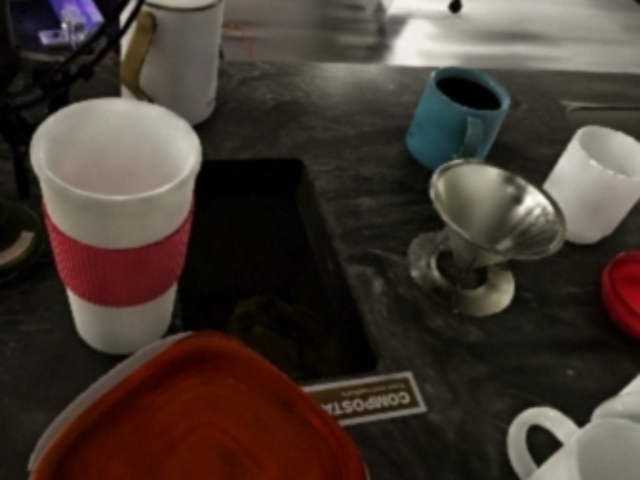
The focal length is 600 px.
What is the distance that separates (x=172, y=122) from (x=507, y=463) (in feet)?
1.047

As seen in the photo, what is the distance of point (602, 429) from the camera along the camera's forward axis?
361mm

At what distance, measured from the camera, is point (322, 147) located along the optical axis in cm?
62.6

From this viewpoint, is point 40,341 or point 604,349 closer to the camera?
point 40,341

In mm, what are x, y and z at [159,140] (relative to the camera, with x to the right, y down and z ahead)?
(-99, -62, 367)

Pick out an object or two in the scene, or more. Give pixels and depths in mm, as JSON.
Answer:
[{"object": "steel coffee filter cone", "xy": [484, 218], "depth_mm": 532}, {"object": "blue mug", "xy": [480, 101], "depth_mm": 637}, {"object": "white cup", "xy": [77, 155], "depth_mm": 359}, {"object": "white mug", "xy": [593, 170], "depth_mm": 546}]

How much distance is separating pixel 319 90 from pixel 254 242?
9.21 inches

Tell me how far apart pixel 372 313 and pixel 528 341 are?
132 mm

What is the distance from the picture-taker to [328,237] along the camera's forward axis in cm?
54.9

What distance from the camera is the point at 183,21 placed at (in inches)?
20.21

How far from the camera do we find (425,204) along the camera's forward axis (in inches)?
23.53

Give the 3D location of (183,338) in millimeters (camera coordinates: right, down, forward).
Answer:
(-86, 62, 380)

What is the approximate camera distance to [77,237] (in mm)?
323

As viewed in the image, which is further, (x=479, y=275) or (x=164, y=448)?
(x=479, y=275)

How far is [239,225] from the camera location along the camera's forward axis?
2.600 feet

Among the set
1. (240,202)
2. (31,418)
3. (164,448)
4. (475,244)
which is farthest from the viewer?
(240,202)

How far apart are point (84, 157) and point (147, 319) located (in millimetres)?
111

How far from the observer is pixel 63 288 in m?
0.444
